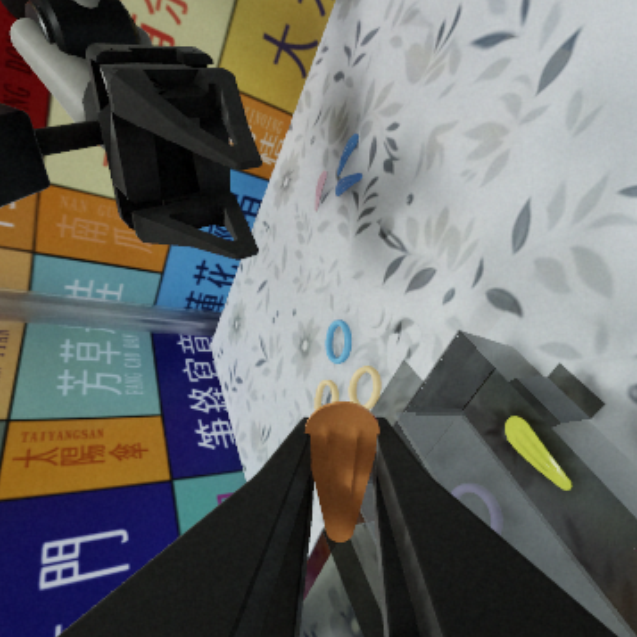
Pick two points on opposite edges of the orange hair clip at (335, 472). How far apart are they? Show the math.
Actual size ≈ 1.5 cm
Opposite edges: (312, 476), (372, 466)
Apparent size = √((372 − 312)² + (476 − 466)²) = 61 px
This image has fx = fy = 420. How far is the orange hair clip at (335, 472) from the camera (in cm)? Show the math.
Distance = focal length × actual size / apparent size = 420 × 1.5 / 61 = 10.3 cm
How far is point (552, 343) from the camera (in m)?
0.23
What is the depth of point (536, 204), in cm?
24.9
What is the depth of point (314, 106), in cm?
49.8
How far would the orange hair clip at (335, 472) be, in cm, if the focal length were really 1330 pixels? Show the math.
Distance = focal length × actual size / apparent size = 1330 × 1.5 / 61 = 32.7 cm
